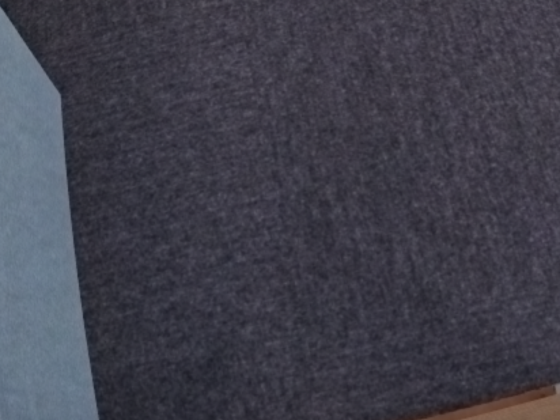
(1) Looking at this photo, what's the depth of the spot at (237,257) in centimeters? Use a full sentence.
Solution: The distance between the lens and the spot at (237,257) is 99.1 cm.
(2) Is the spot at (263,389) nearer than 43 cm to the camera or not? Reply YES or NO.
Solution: NO
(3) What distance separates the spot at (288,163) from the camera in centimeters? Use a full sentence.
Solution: Relative to the camera, the spot at (288,163) sits at a depth of 103.1 cm.
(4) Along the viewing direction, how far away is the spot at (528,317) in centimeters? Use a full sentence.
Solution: The distance between the lens and the spot at (528,317) is 92.8 cm.
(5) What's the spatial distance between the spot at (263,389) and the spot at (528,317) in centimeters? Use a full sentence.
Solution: The estimated distance from the spot at (528,317) to the spot at (263,389) is 39.4 cm.
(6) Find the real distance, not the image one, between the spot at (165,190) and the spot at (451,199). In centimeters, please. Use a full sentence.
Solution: A straight line from the spot at (165,190) to the spot at (451,199) would be 43.2 cm long.
